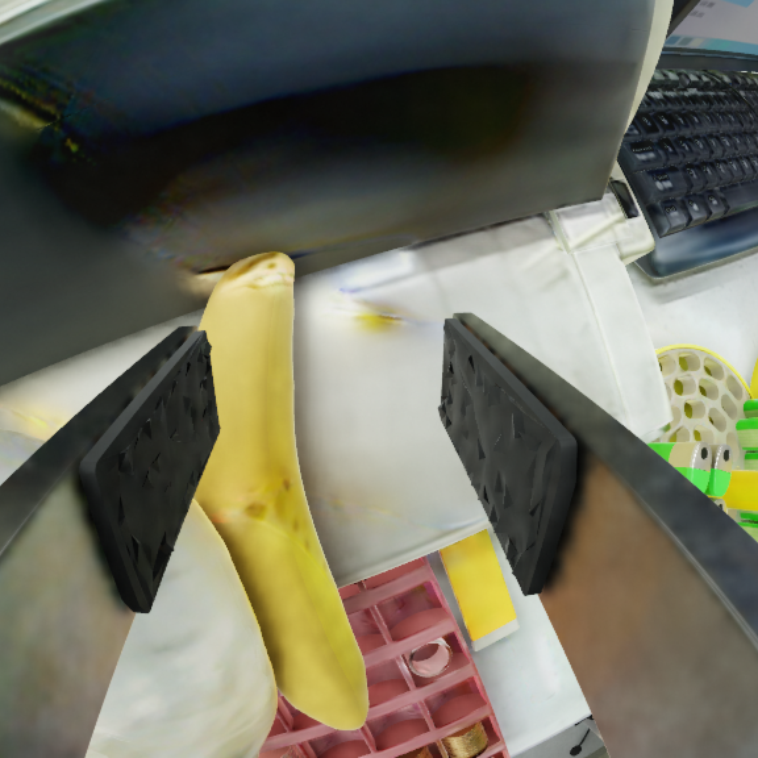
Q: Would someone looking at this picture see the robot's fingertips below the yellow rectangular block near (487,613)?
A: No.
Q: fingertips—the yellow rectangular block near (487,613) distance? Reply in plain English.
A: It's 17.4 centimeters.
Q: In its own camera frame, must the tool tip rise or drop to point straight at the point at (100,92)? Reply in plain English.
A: Camera frame says up.
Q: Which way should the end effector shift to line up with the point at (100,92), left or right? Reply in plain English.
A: Going by the photo, left.
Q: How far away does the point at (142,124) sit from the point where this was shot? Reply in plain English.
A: About 9.3 centimeters from the camera.
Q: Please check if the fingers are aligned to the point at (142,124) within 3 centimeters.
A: No
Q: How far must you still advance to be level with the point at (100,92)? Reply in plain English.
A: 1.3 centimeters more.
